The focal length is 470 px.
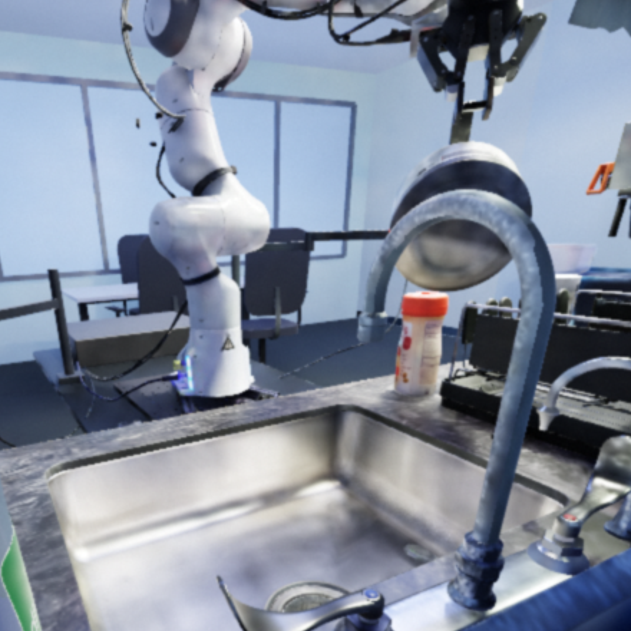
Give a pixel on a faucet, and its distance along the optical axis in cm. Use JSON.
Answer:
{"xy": [544, 562], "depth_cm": 38.6}

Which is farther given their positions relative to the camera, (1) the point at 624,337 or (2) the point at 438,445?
(2) the point at 438,445

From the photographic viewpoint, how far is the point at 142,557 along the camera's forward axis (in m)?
0.575

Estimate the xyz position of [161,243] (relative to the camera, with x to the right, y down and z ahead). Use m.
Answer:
(-0.305, -0.113, 0.921)

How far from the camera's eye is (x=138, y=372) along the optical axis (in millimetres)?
1355

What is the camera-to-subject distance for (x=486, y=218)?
334 millimetres

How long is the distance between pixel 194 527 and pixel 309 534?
18.0 cm

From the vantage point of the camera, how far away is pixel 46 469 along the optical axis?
0.536 m

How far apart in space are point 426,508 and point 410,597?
398 millimetres

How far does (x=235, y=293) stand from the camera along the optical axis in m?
1.008

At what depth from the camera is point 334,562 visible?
23.95 inches

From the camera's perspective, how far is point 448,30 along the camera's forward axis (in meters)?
0.725

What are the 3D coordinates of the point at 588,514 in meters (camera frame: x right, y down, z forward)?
(0.213, 0.172, 0.405)

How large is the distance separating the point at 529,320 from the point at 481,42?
503 mm

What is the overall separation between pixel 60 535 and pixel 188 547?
25.4 cm

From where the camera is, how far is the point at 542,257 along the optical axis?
312mm
